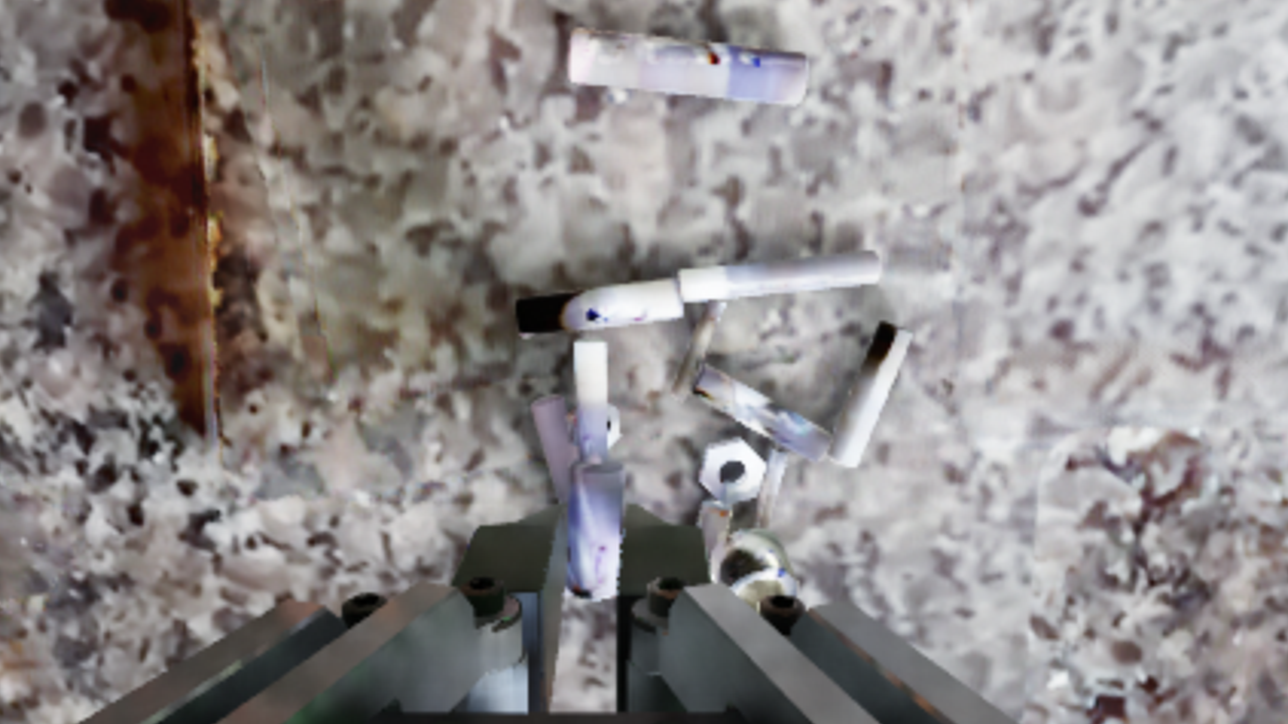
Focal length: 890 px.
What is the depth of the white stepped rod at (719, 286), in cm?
17.4
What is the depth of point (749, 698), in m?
0.079
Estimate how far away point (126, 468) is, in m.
0.184
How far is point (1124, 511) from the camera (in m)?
0.188
